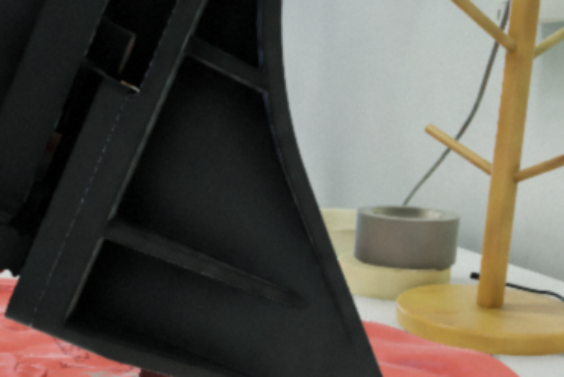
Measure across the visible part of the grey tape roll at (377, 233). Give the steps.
Real span ~ 10.0 cm
Edges: (355, 233), (458, 241)
Apparent span = sqrt((458 - 355)**2 + (241 - 233)**2) = 103 px
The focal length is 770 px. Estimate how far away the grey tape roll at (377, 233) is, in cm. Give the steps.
Distance from the camera = focal length * real span / apparent span = 770 * 10.0 / 103 = 74.8 cm
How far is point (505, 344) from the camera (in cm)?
58.8
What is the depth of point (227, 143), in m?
0.16
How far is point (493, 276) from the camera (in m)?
0.64
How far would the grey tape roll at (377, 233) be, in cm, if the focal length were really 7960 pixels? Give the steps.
Distance from the camera = focal length * real span / apparent span = 7960 * 10.0 / 103 = 772.8 cm
